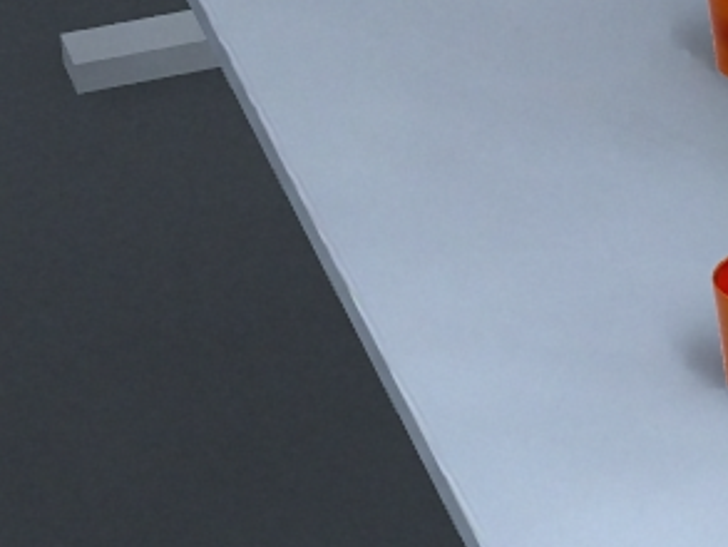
Question: What's the length of the vector from the point at x=642, y=336 to the point at x=286, y=48? Report lengths in m. Tell me briefly.
Answer: roughly 0.48 m

Question: Estimate how far from the lens the point at x=687, y=508 is. Report lengths in m. Tell me briefly.
Answer: 2.69 m.

Question: How far into the scene is the point at x=229, y=53, counting from the camera? Report lengths in m. Tell me briefly.
Answer: The camera is 3.21 m from the point at x=229, y=53.

Question: Estimate, in the real 3D scene, the distance from the point at x=687, y=508 to the point at x=296, y=125. Report lengths in m. Tell me briefly.
Answer: About 0.55 m apart.

Question: What's the z-distance of the point at x=393, y=210 from the camera? Report lengths in m. Tell me briefly.
Answer: About 3.01 m.

Question: The point at x=642, y=336 — depth? Report lengths in m. Tell me briefly.
Answer: I'd say 2.85 m.

Question: Please tell me the depth of the point at x=286, y=48 as seen from the camera. Report lengths in m. Tell me briefly.
Answer: Its depth is about 3.21 m.

